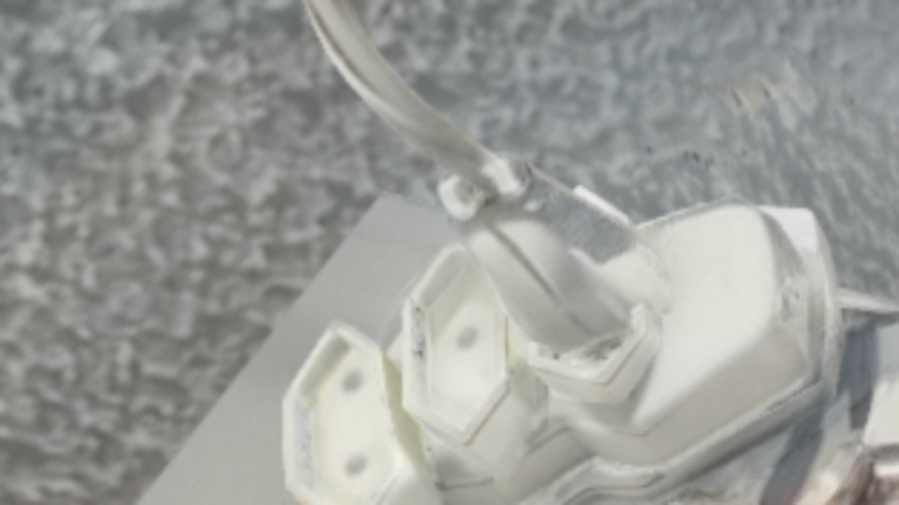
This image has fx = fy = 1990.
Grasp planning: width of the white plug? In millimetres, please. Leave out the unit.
24
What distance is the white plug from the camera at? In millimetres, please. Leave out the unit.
351
